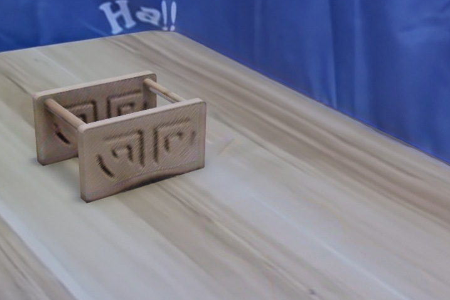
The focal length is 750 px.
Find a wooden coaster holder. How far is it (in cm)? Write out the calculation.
Pixel: (106, 128)
Endpoints: (36, 152), (205, 119)
Apparent size = sqrt((205 - 36)^2 + (152 - 119)^2) = 172 px
Physical size ≈ 13.7 cm
Distance from the camera = focal length * physical size / apparent size = 750 * 13.7 / 172 = 59.7 cm
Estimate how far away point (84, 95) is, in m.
0.60
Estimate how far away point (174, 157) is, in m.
0.60
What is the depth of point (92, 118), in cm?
61.8
